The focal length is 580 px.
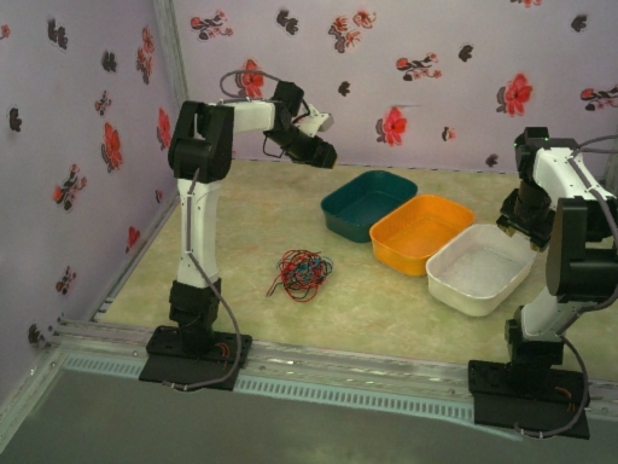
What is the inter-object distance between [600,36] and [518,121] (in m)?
0.276

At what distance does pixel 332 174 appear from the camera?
167.0 cm

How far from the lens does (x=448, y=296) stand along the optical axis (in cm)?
119.3

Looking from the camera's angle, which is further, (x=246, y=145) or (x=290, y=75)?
(x=246, y=145)

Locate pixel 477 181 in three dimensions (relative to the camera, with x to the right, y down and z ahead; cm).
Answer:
(46.2, -13.7, 160.4)

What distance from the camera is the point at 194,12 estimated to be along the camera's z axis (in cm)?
157.6

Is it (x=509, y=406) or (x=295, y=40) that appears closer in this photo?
(x=509, y=406)

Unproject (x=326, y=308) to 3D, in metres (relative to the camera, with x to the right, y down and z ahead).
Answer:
(0.037, 0.161, 1.227)

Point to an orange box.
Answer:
[403, 249]

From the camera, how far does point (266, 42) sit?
5.205ft

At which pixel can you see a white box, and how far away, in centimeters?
[464,272], 129.4 centimeters

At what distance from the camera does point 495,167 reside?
1664 mm

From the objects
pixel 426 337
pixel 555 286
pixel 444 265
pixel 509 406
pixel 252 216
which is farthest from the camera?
pixel 252 216

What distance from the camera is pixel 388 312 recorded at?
47.65 inches

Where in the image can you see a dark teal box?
(354, 197)

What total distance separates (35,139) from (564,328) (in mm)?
982

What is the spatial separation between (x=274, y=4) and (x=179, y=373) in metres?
0.972

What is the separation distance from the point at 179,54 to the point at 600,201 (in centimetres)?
125.1

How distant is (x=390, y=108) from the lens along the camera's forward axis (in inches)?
63.98

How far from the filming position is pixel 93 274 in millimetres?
1345
